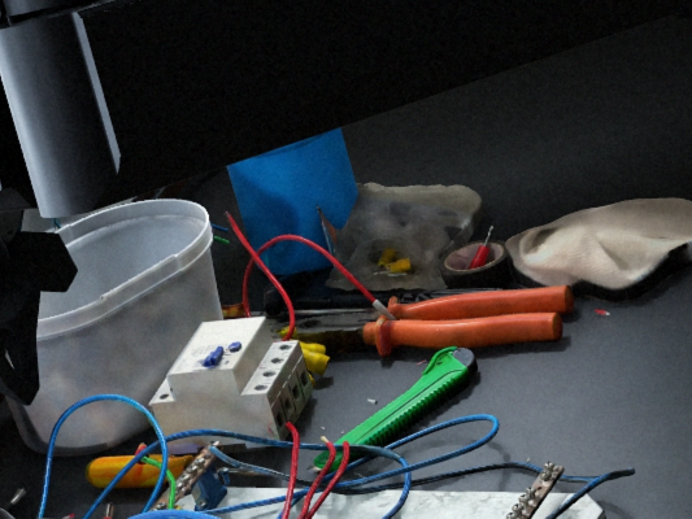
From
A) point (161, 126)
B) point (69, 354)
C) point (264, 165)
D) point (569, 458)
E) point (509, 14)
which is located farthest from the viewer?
point (264, 165)

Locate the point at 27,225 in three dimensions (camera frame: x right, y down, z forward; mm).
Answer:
(-232, -25, 2243)

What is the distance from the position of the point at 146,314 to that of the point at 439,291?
21.6cm

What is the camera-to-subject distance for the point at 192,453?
6.758 feet

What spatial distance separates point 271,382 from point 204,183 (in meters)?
0.509

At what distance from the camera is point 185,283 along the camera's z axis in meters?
2.109

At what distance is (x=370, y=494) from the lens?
1.930 meters

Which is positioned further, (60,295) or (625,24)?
(60,295)

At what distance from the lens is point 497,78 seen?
100.31 inches

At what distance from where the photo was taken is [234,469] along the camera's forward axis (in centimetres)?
201.2

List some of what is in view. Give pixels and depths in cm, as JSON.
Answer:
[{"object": "green utility knife", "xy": [432, 387], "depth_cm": 203.5}, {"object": "thin red wire", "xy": [281, 334], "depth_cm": 213.5}, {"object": "orange pliers", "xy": [473, 323], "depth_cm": 209.0}, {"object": "white cloth", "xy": [671, 234], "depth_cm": 213.8}]

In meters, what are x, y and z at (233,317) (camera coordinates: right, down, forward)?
(-0.081, 0.042, 2.212)

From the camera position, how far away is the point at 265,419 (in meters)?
2.015

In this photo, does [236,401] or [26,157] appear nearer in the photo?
[26,157]

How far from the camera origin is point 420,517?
188.8 centimetres

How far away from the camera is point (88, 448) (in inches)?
82.71

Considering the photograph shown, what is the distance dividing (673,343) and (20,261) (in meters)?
0.552

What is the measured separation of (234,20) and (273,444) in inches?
27.53
